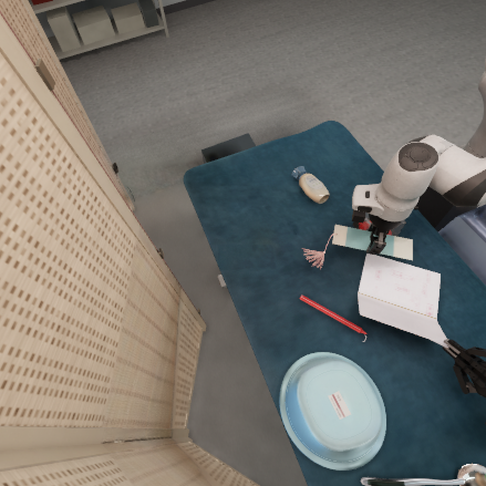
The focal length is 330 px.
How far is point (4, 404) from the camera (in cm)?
47.0
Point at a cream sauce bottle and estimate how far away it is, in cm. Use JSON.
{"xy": [314, 193], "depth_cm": 115.0}
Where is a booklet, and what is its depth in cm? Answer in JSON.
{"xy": [399, 296], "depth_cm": 96.0}
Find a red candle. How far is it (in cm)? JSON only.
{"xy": [317, 306], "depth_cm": 96.2}
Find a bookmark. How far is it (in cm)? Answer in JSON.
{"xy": [363, 237], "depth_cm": 94.4}
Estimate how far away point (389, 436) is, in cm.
78.7
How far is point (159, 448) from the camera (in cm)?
101.6
